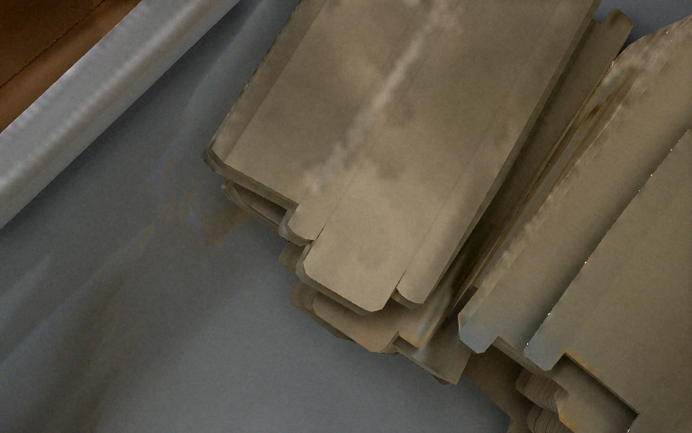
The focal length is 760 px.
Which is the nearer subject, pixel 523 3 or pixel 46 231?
pixel 523 3

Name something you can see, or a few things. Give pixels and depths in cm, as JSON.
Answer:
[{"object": "flat tan cardboard", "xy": [443, 117], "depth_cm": 22.0}, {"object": "white plastic tub", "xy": [129, 51], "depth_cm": 20.5}, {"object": "card blanks", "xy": [293, 239], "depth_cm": 21.6}]

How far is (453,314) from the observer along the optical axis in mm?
233

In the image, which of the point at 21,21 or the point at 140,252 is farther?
the point at 140,252

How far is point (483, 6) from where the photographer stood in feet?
0.74

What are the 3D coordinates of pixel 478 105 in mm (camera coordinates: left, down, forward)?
(-39, -32, 221)

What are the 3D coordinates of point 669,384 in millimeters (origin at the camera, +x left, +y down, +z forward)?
(-88, 46, 205)

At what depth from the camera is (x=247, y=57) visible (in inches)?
11.96

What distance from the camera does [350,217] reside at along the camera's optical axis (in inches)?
8.41

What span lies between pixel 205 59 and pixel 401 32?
0.350 ft

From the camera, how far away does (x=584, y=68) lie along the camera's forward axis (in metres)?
0.24

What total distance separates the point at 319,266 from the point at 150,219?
0.353ft

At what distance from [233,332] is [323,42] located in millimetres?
122

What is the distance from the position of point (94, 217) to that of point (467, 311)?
154mm

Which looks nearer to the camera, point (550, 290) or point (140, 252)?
point (550, 290)

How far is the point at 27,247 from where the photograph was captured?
0.944 ft

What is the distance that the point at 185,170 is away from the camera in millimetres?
296

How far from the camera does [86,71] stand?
203mm
